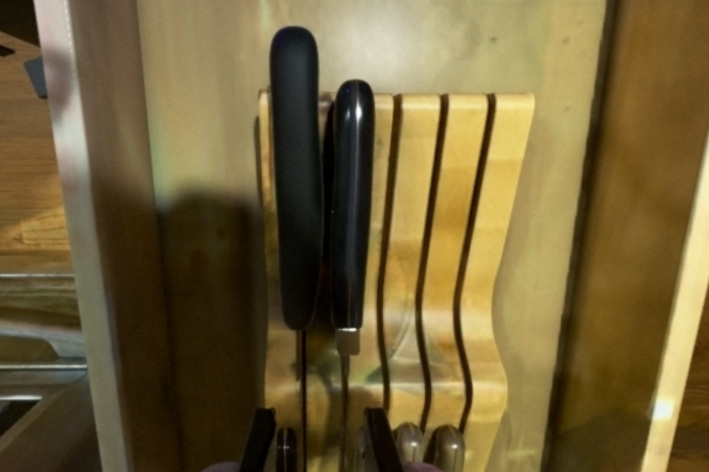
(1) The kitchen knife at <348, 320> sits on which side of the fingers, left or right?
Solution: right
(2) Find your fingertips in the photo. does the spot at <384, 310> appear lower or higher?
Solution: Higher.
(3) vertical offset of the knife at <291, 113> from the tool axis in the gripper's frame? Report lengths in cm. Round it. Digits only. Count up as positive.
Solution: 11
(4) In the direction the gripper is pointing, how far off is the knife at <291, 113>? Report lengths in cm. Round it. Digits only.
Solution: 6
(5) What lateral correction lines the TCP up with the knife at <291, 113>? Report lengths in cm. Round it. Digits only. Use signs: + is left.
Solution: 1
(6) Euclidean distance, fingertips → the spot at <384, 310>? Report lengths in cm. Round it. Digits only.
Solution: 12
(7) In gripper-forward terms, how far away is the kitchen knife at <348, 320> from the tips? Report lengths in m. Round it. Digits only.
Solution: 0.07
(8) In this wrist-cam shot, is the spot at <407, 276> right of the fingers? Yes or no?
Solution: Yes.
